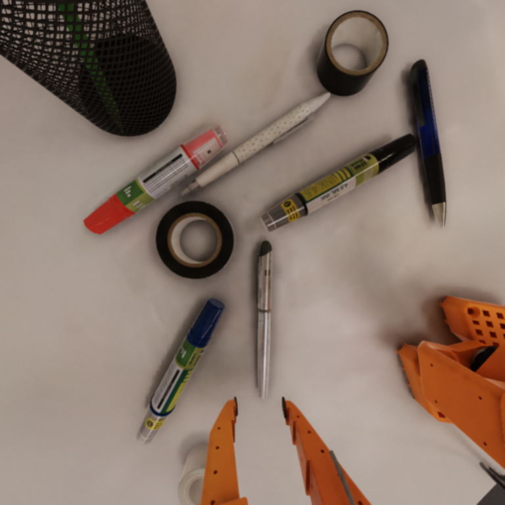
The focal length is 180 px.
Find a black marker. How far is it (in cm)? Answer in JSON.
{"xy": [361, 167], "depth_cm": 13.3}
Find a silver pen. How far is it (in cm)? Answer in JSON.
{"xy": [264, 348], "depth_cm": 14.9}
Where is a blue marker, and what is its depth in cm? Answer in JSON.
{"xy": [157, 403], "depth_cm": 14.3}
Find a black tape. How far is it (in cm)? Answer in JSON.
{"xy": [179, 260], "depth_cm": 14.1}
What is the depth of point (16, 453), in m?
0.166
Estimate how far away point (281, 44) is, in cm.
14.9
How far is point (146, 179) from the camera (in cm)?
13.5
